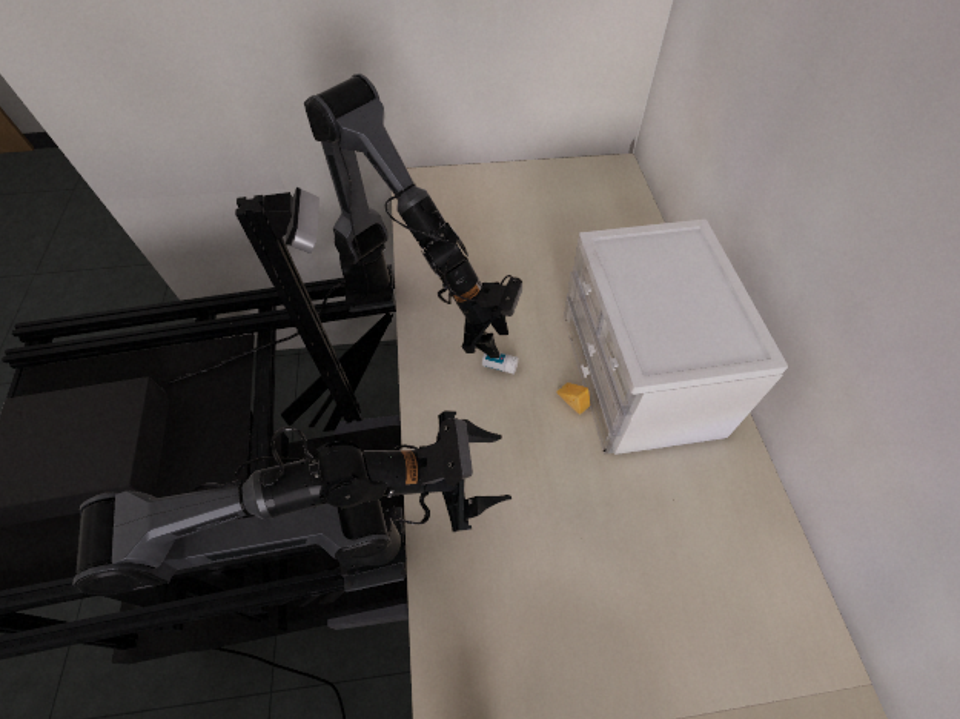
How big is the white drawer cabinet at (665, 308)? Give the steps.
Actual span: about 41.6 cm
Opposite edges: (640, 226), (705, 440)
Span in the image = sqrt((705 - 640)^2 + (440 - 226)^2) = 224 px
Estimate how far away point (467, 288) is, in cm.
85.1
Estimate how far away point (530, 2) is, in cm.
108.7
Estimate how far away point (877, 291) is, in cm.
66.7
